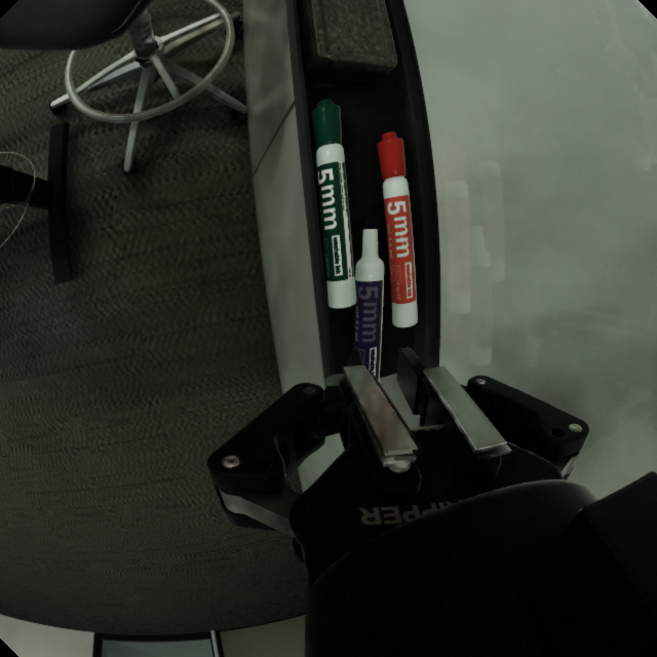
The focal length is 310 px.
How much distance separates the camera from the red marker at (399, 264)?
18.0 cm
How much distance separates the camera from pixel (169, 565)?
124.0 cm
How much distance separates the camera from the green marker at (341, 259)?
16.5 cm
How much distance separates the camera from the black office chair at (157, 61)?
53.0 cm
How much distance separates the camera from pixel (82, 220)?
76.8 cm
How much distance separates the camera from pixel (559, 180)?
9.2 cm
